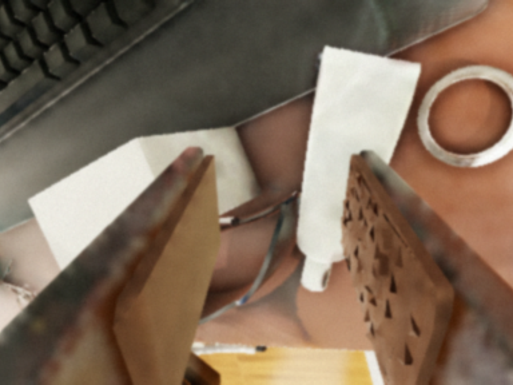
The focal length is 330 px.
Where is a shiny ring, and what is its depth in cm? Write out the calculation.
Position in the image: (481, 71)
Opposite edges: (474, 65), (474, 165)
Size in pixels = 165 - 65 = 100 px
True size ~ 4.4 cm
Distance = focal length * true size / size in pixels = 330 * 4.4 / 100 = 14.5 cm
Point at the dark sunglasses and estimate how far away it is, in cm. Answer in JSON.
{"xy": [289, 230], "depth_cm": 19.1}
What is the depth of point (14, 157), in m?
0.28
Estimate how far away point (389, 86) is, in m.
0.16
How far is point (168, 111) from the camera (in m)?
0.21
